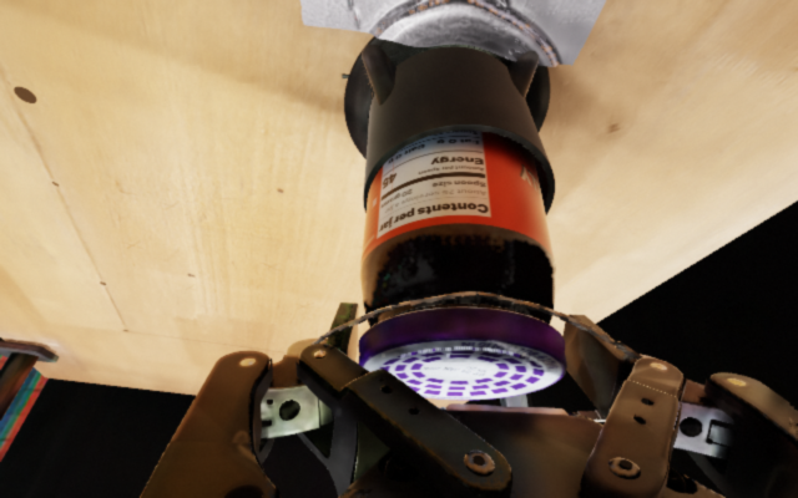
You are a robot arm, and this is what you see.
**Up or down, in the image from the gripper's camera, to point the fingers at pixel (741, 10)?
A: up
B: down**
A

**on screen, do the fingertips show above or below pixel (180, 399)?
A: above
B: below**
A

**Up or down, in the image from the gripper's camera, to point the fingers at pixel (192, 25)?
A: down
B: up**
B

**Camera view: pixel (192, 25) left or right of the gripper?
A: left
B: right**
A

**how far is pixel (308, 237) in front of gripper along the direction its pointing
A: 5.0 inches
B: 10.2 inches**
A

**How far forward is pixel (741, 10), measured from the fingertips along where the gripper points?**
0.9 inches

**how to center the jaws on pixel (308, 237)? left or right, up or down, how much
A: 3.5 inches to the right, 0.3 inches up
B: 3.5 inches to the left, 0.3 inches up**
B

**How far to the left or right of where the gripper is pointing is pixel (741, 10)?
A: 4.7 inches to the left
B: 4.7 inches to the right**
B

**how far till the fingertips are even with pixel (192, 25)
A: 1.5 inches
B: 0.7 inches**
A

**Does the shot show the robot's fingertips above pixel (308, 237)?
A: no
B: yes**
A

